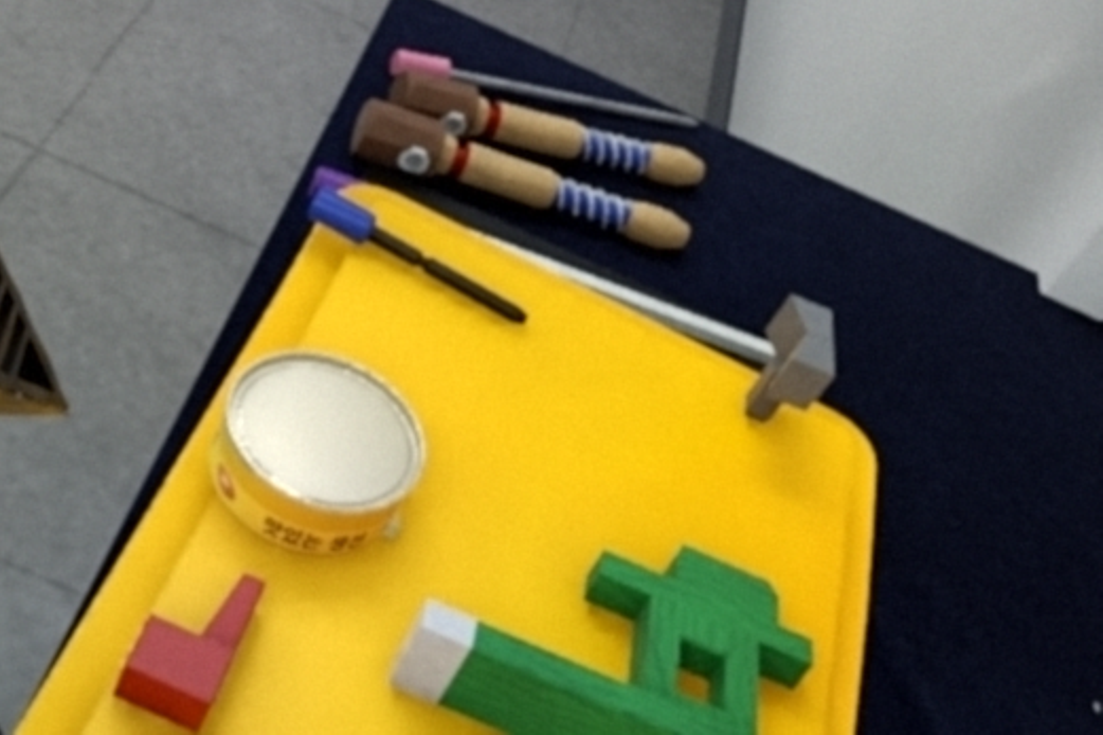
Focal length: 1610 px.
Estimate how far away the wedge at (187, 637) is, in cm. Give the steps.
Real span: about 3.0 cm
Edges: (146, 619), (232, 658)
Apparent span = sqrt((232 - 146)^2 + (658 - 619)^2) = 94 px
Depth = focal length * real span / apparent span = 1610 * 3.0 / 94 = 51.4 cm
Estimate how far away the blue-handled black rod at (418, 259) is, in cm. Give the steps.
Real span: about 10.6 cm
Edges: (313, 199), (526, 321)
Apparent span = sqrt((526 - 313)^2 + (321 - 199)^2) = 245 px
Depth = focal length * real span / apparent span = 1610 * 10.6 / 245 = 69.7 cm
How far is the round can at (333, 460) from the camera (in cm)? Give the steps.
Real span: about 7.2 cm
Edges: (220, 423), (412, 487)
Apparent span = sqrt((412 - 220)^2 + (487 - 423)^2) = 202 px
Depth = focal length * real span / apparent span = 1610 * 7.2 / 202 = 57.4 cm
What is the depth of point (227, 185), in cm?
210.8
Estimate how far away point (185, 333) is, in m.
1.891
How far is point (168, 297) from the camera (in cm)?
192.2
